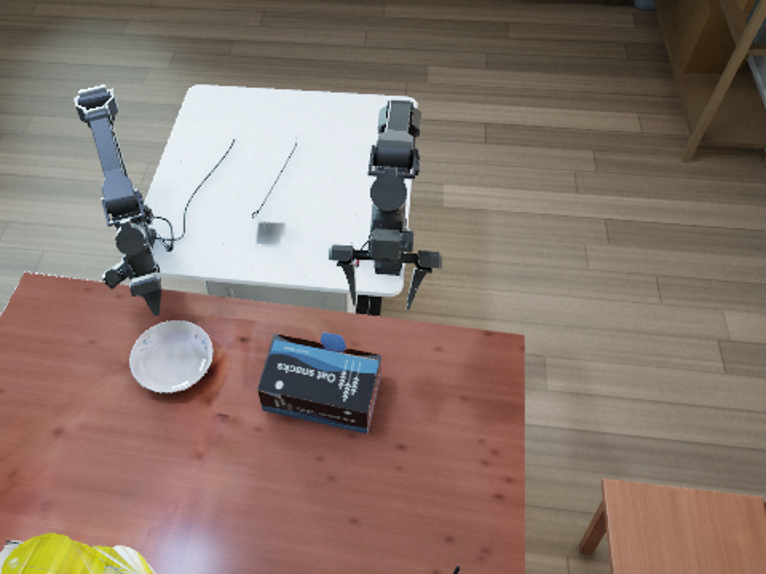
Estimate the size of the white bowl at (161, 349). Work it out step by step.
Real span ≈ 17.3 cm
Opposite edges: (131, 356), (211, 356)
Apparent span = 211 - 131 = 80 px
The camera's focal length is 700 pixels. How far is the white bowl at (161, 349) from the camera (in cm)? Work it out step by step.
Distance from the camera = focal length · real span / apparent span = 700 · 17.3 / 80 = 151.4 cm
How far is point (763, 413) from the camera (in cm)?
220.5
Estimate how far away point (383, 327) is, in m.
1.568
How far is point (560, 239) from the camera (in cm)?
266.5
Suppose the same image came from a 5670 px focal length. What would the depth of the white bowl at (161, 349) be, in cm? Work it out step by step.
Distance from the camera = focal length · real span / apparent span = 5670 · 17.3 / 80 = 1226.1 cm
